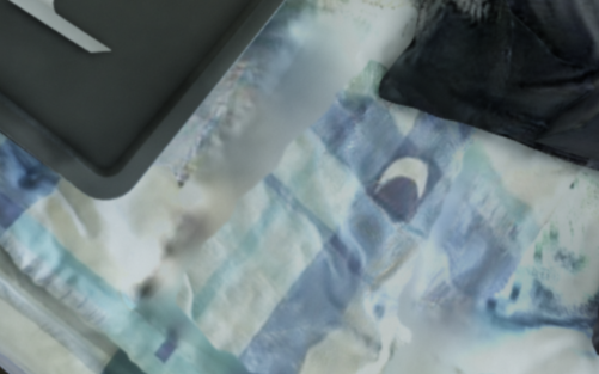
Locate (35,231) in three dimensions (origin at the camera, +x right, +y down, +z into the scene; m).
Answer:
(-0.229, 0.038, 0.597)

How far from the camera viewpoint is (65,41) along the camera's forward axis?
54.0 cm

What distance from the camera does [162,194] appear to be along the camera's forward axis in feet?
2.16

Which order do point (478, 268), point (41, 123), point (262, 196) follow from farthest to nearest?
point (478, 268) → point (262, 196) → point (41, 123)

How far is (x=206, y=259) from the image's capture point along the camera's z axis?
66.2cm

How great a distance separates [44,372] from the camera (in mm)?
595

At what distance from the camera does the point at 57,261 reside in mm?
609

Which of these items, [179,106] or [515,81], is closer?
[179,106]

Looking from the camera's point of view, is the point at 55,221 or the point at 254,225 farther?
the point at 254,225

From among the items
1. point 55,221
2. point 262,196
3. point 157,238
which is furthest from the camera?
point 262,196

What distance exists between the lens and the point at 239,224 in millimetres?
678

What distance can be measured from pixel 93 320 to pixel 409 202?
344 mm

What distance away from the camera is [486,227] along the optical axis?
2.580ft

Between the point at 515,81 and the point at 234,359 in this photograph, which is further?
the point at 515,81

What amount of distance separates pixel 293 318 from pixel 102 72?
29.8 centimetres

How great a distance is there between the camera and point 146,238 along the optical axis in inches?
25.27

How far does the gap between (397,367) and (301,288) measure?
129mm

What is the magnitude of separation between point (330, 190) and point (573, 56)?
0.34 meters

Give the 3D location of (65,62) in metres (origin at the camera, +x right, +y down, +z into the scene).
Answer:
(-0.183, -0.097, 0.538)

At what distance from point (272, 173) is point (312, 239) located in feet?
0.26

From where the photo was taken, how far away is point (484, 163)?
0.79 metres

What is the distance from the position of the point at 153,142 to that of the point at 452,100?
0.36m

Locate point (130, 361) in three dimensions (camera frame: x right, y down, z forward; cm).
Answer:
(-15.1, 15.6, 61.9)
